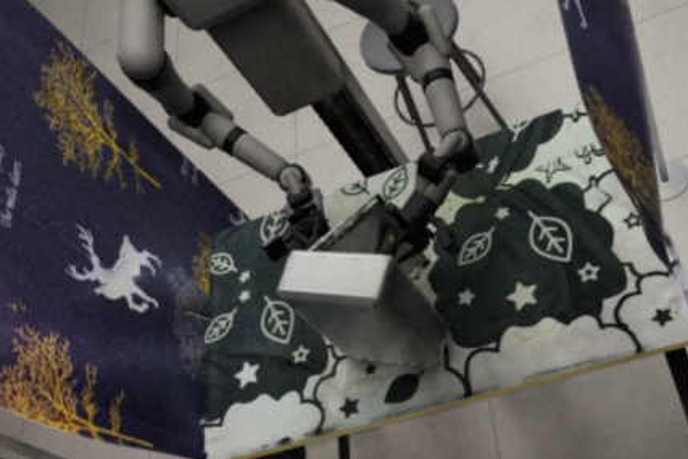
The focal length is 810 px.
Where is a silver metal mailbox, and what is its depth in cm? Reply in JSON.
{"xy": [318, 285], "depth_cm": 138.8}
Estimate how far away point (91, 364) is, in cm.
145.3
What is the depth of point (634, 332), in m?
1.44
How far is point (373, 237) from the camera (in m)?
1.52
